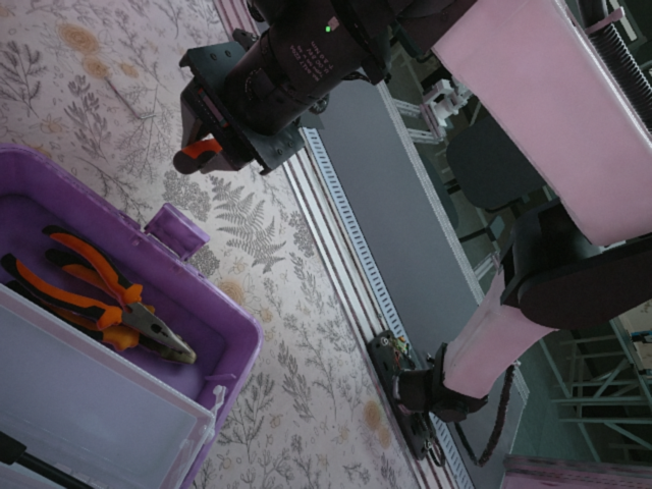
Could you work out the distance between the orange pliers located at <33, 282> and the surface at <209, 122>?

Around 18.6 centimetres, point to point.

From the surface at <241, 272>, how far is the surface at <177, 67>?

I get 32.0 centimetres.

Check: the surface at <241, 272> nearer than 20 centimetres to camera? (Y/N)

N

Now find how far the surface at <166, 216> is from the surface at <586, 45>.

Best guess: 31.5 centimetres.

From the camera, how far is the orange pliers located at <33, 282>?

I'd estimate 24.6 centimetres.

